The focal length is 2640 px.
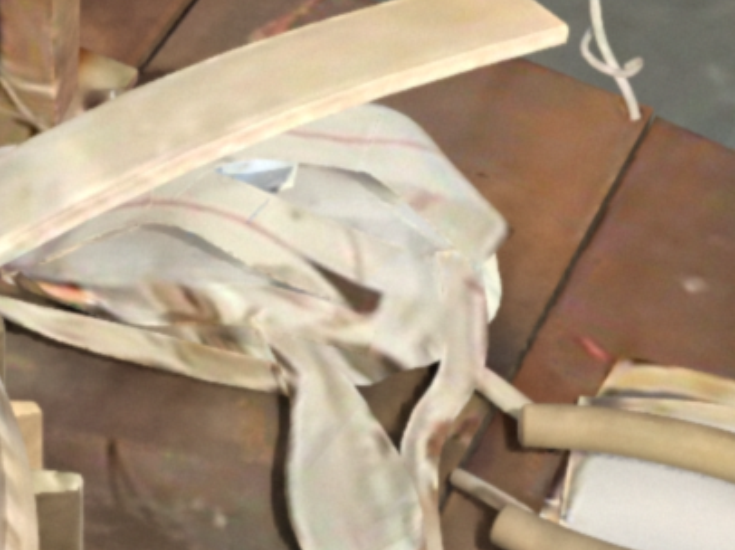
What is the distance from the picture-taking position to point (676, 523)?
2.381 ft

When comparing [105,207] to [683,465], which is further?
[683,465]

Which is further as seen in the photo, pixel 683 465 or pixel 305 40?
pixel 683 465

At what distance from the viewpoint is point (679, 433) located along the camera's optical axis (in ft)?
2.385

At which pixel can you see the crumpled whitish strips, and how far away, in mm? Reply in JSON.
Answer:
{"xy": [234, 265], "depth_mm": 760}

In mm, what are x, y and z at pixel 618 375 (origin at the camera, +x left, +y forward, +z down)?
(-73, 768, 29)

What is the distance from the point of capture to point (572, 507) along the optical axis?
73.0 cm

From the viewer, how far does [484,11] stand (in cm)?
42.9

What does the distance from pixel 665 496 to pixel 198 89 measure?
356mm

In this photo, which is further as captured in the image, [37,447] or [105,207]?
[37,447]

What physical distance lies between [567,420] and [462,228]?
0.069m

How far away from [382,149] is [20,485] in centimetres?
25.9

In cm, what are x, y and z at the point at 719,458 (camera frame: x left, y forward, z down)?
(-9.7, 72.6, 5.1)

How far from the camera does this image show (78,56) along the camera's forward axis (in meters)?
0.817

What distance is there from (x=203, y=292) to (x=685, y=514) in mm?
150

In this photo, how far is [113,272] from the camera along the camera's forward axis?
759 millimetres

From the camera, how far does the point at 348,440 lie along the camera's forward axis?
725 mm

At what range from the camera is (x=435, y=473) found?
2.359ft

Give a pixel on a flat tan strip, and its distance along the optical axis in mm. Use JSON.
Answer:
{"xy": [332, 76], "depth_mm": 408}
